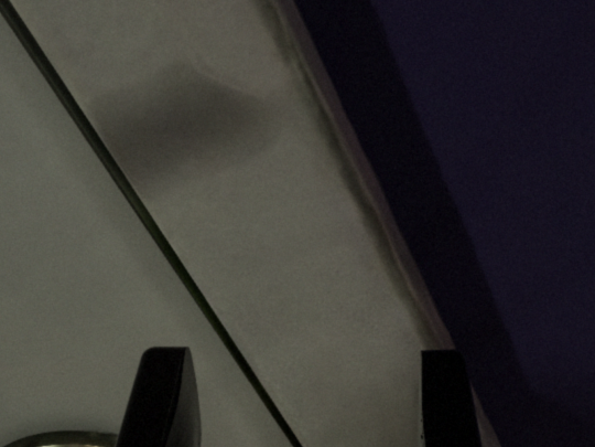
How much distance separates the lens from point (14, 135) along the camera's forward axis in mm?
184

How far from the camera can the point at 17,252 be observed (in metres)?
0.200

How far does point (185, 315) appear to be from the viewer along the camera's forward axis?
20.8cm

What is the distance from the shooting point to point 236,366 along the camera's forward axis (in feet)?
0.710

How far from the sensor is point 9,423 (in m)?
0.229

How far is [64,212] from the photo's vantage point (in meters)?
0.194

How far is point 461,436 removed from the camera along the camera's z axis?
119 millimetres

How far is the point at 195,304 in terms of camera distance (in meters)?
0.206

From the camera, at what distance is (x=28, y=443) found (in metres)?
0.228
